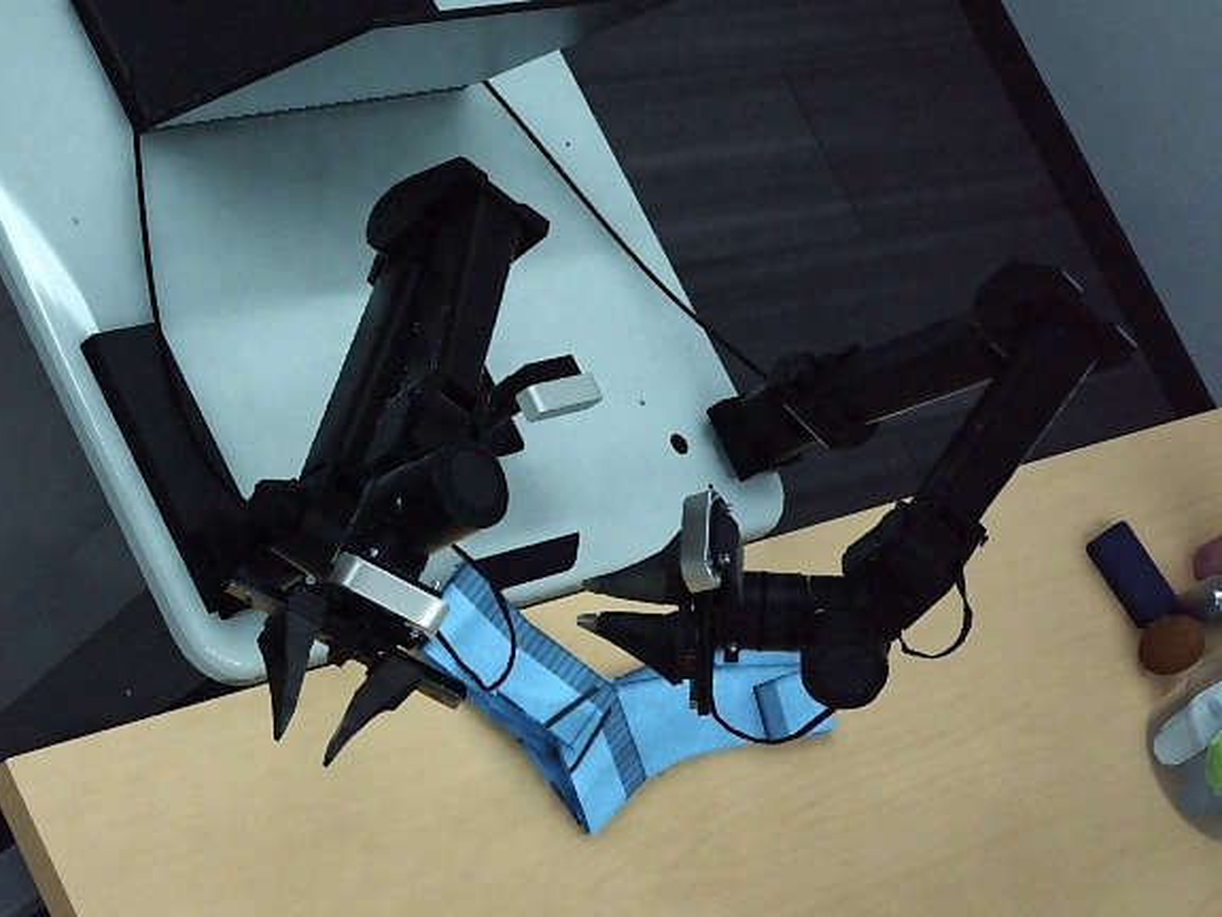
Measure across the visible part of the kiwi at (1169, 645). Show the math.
True span ≈ 5.6 cm
Edges: (1139, 645), (1204, 645)
Span in pixels = 1204 - 1139 = 65 px
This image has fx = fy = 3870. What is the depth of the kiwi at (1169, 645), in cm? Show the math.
Depth = focal length × true span / span in pixels = 3870 × 5.6 / 65 = 333.4 cm
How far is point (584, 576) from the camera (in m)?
3.04
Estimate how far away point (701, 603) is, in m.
2.78
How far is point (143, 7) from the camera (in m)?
2.98
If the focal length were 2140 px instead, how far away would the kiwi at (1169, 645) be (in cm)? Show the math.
Depth = focal length × true span / span in pixels = 2140 × 5.6 / 65 = 184.4 cm
